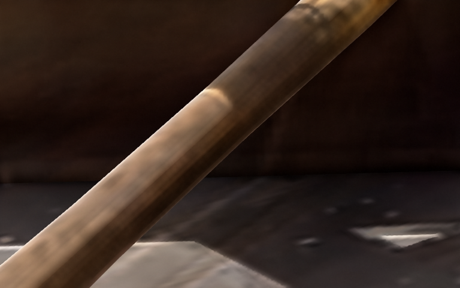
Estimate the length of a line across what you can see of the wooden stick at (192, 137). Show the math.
Actual span ≈ 2.2 cm
Edges: (173, 115), (217, 165)
Span in the image = sqrt((217 - 173)^2 + (165 - 115)^2) = 67 px
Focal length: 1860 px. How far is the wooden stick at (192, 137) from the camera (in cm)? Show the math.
Depth = focal length * actual span / span in the image = 1860 * 2.2 / 67 = 61.1 cm
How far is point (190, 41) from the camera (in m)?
0.67
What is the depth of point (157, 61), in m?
0.68
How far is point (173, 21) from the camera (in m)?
0.67
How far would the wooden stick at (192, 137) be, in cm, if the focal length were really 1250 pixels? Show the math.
Depth = focal length * actual span / span in the image = 1250 * 2.2 / 67 = 41.0 cm
